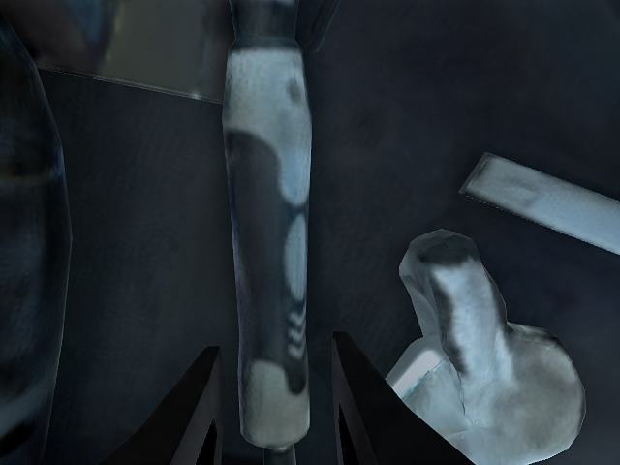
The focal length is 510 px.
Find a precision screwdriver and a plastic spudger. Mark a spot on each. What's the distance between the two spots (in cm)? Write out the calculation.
Precision screwdriver: pixel (256, 96), depth ≈ 9.3 cm
Plastic spudger: pixel (530, 202), depth ≈ 10.7 cm
Gap in the image plane ≈ 5.9 cm
Depth gap = 10.7 − 9.3 = 1.4 cm
Total distance = √(gap in the image plane² + depth gap²) = √(5.9² + 1.4²) = 6.1 cm
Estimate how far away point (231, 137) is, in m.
0.097
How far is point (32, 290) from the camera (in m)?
0.087
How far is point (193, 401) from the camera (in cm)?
8.6
